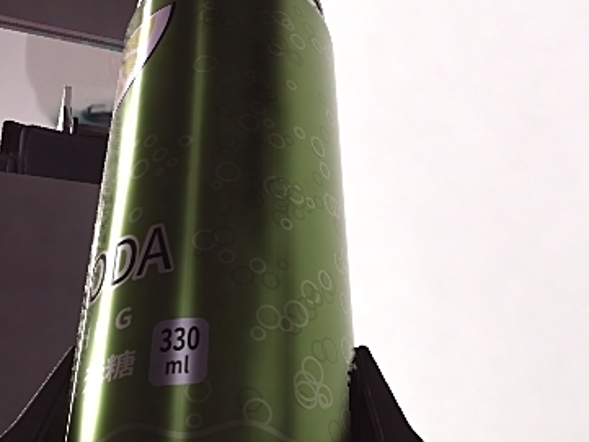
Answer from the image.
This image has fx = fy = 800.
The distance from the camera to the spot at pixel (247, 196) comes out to 15.7 cm.
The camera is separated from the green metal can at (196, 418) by 12.8 cm.
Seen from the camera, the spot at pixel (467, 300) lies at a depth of 43.0 cm.
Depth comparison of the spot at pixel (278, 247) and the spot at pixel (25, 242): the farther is the spot at pixel (25, 242).
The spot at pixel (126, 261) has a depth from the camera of 15.2 cm.
